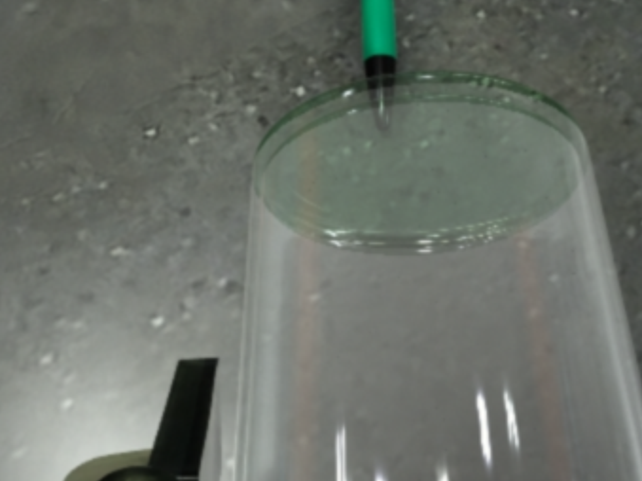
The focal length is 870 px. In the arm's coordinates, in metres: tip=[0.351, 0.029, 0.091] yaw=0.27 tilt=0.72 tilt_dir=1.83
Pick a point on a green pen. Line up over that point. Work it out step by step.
Green pen: pixel (377, 40)
Where the gripper would land: (414, 430)
Offset right in the picture ≈ -0.004 m
Offset up in the picture ≈ 0.110 m
Picture right, in the arm's axes = (cos(yaw), sin(yaw)) = (cos(0.27), sin(0.27)) = (0.964, 0.267)
Picture up, in the arm's axes = (-sin(yaw), cos(yaw)) = (-0.267, 0.964)
Move = offset right · picture right + offset up · picture up = -0.004 · (0.964, 0.267) + 0.110 · (-0.267, 0.964) = (-0.033, 0.105) m
Target = tip + move = (0.351, 0.029) + (-0.033, 0.105) = (0.318, 0.134) m
Distance to move = √((-0.033)² + 0.105²) = 0.110 m
Lined up already (within 0.02 m)? 0.110 ≥ 0.02, so no
